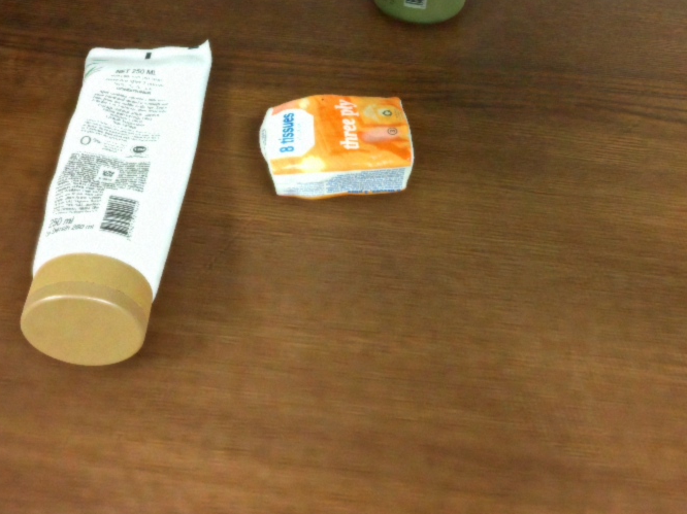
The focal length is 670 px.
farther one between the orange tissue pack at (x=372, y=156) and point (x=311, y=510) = orange tissue pack at (x=372, y=156)
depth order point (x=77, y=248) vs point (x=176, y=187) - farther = point (x=176, y=187)
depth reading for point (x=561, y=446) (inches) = 11.0
